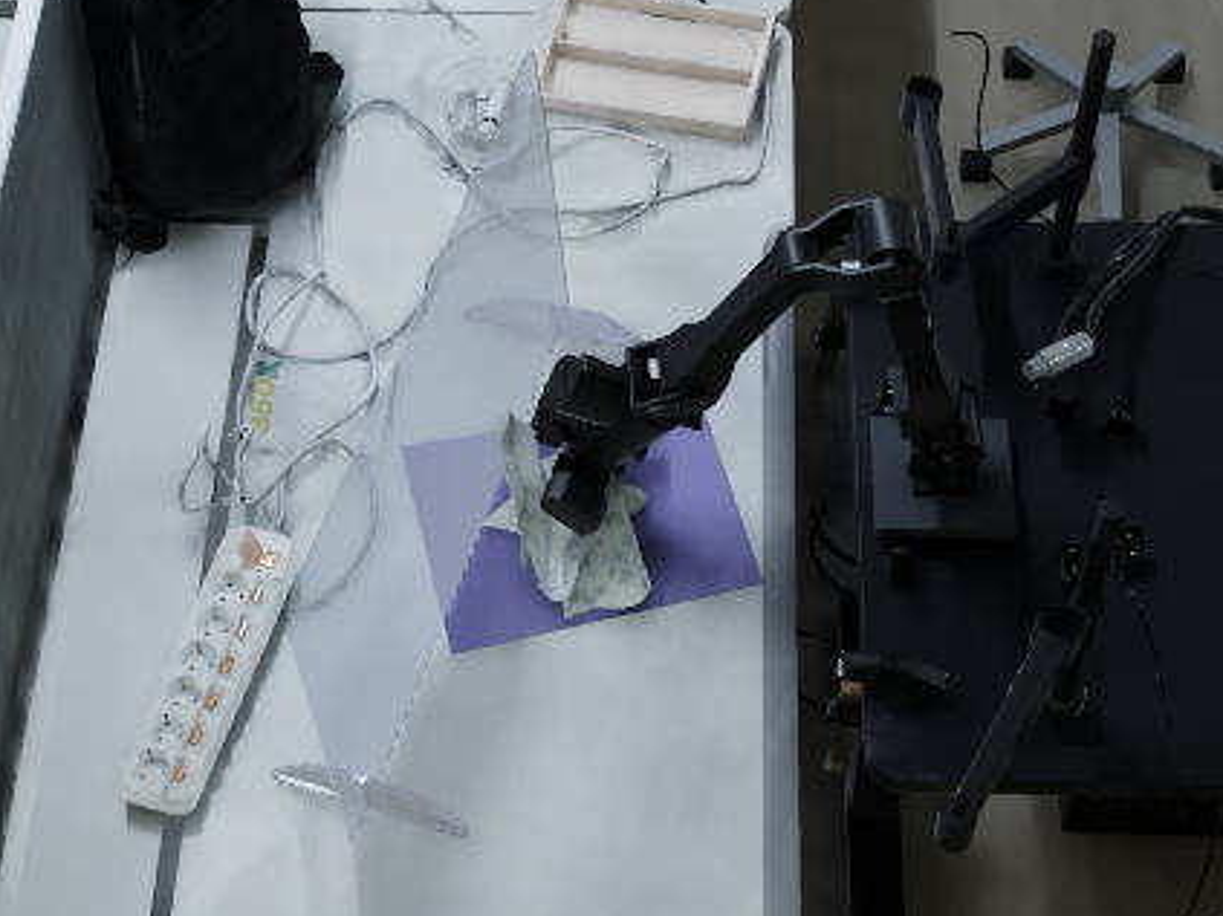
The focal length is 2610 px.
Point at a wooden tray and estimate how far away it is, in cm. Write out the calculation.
Position in the image: (695, 59)
Edges: (526, 42), (763, 79)
Size in pixels = √((763 - 526)² + (79 - 42)²) = 240 px
True size ≈ 28.2 cm
Depth = focal length · true size / size in pixels = 2610 · 28.2 / 240 = 306.7 cm
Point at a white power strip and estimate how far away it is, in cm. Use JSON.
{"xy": [226, 611], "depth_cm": 259.7}
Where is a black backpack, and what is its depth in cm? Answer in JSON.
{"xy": [192, 1], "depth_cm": 273.7}
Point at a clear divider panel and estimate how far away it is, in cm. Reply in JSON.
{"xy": [409, 536], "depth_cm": 245.2}
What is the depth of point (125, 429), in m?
2.78
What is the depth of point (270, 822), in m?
2.50
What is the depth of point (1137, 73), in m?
3.89
